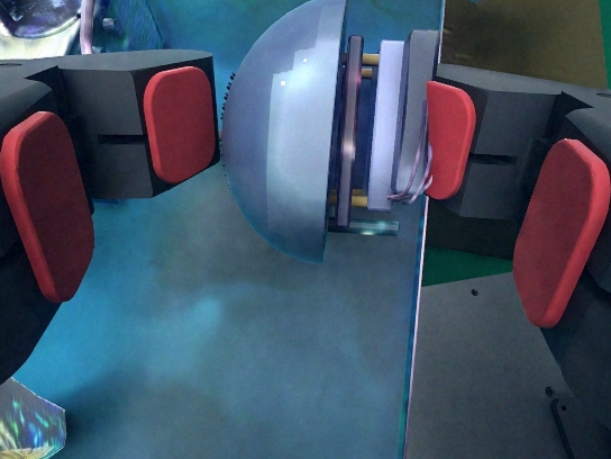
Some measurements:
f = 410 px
dist pixel <390, 50> to the grey cover near <293, 141> = 5 cm
the grey cover near <293, 141> depth from viewpoint = 12 cm
farther from camera (pixel <583, 347> vs pixel <390, 50>) = pixel <390, 50>
pixel <483, 228> / pixel <64, 80> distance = 90 cm
pixel <75, 255> distance from viewpoint = 9 cm
farther-by pixel <431, 313> vs pixel <121, 183> = 44 cm
depth of pixel <64, 80> = 11 cm
